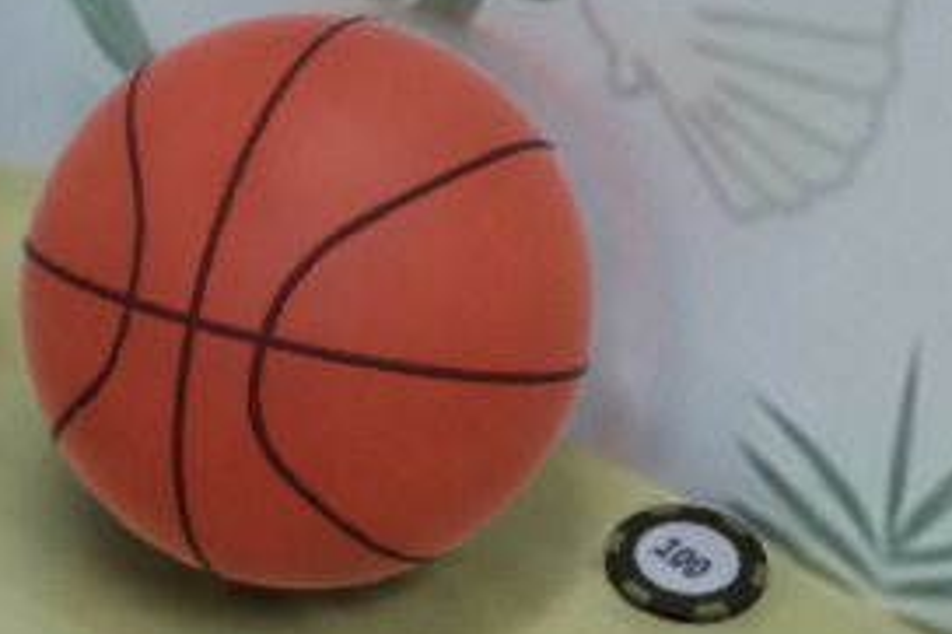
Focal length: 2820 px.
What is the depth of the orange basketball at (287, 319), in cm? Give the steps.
Physical size ≈ 12.6 cm
Opposite edges: (103, 504), (510, 96)
Apparent size = √((510 - 103)² + (504 - 96)²) = 576 px
Depth = focal length × physical size / apparent size = 2820 × 12.6 / 576 = 61.7 cm
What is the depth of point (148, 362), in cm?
59.1
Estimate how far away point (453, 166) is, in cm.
60.1
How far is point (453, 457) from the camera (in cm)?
60.1
